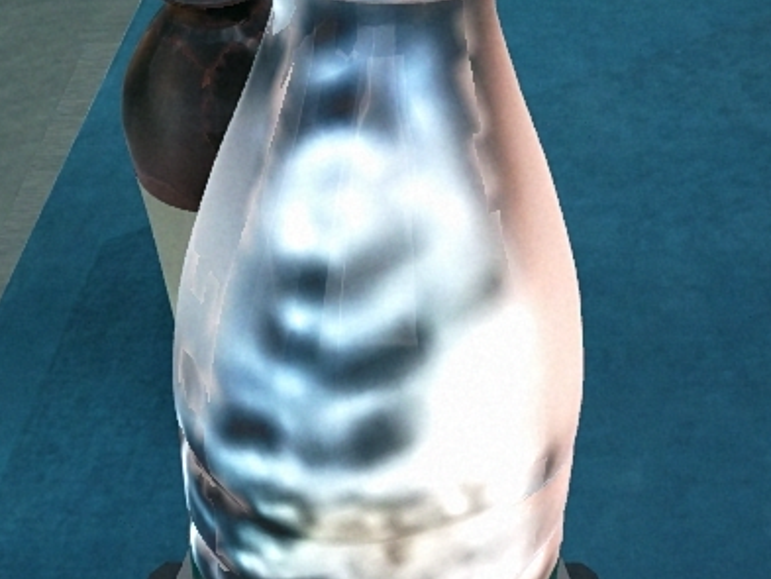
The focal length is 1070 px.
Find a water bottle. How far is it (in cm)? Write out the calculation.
Position in the image: (365, 532)
Endpoints: (177, 318), (580, 318)
Size in the image = 580 − 177 = 403 px
True size ≈ 5.7 cm
Distance = focal length × true size / size in the image = 1070 × 5.7 / 403 = 15.1 cm
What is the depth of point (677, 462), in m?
0.39
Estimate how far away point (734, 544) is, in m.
0.36
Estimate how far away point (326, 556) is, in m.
0.15
